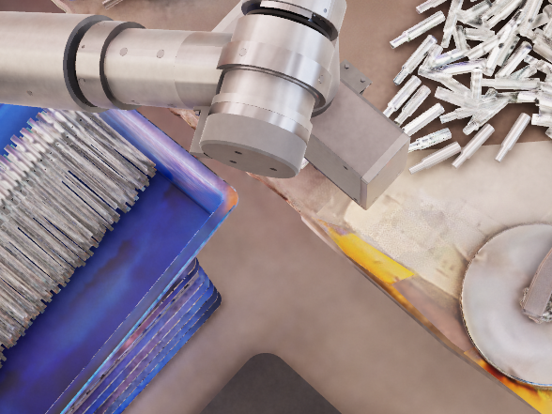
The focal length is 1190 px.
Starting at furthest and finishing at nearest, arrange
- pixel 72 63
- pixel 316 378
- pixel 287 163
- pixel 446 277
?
pixel 316 378
pixel 446 277
pixel 72 63
pixel 287 163

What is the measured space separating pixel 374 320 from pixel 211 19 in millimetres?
600

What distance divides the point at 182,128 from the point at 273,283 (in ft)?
0.788

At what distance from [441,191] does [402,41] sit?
12.9 centimetres

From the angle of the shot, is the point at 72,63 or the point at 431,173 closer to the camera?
the point at 72,63

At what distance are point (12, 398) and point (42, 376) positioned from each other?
1.45 inches

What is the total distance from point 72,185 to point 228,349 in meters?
0.382

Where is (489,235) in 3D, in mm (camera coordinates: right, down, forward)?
(170, 22, 947)

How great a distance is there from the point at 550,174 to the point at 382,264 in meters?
0.154

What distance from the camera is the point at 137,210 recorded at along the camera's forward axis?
48.82 inches

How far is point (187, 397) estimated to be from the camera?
1483 mm

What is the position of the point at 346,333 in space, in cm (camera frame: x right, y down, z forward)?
(8.9, 15.9, 148.9)

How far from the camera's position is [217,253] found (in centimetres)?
152.2

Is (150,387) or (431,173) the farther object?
(150,387)

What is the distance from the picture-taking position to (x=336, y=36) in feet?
2.158

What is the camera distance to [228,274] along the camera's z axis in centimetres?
151.5

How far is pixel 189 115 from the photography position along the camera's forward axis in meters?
0.983

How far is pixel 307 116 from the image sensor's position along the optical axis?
0.638 m

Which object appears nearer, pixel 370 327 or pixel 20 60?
pixel 20 60

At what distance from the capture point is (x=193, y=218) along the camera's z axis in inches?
48.58

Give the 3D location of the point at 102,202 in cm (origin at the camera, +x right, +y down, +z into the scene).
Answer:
(-17.9, -0.5, 122.7)

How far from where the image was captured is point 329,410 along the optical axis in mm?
1428

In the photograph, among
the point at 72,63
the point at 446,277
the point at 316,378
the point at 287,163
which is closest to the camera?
the point at 287,163
